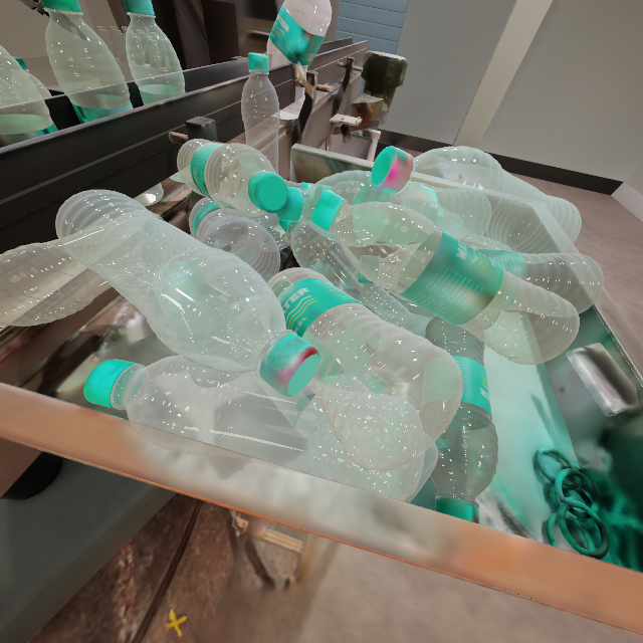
Give me the difference in range between the green rings at 562,517 and the plastic bottle at 181,301, the first being farther. Measure in cm. A rough figure will do. Answer: Roughly 9 cm.
Give me the difference in range between the spot at pixel 93,552 and the clear bottle at 67,49, the first being farther. Measure in cm. A rough figure will do. Answer: Roughly 43 cm.
Give me the difference in range between the spot at pixel 472,287 and the spot at pixel 287,370, the first being farther. Measure in cm. A rough figure will do. Answer: Roughly 8 cm.
Order the spot at pixel 415,558 and the spot at pixel 307,132 by distance to the camera: which is closest? Answer: the spot at pixel 415,558
Could you work out the distance between the plastic bottle at 181,301 and the clear bottle at 67,49? Measure in cm. A rough figure will do. Answer: Estimated: 35 cm.
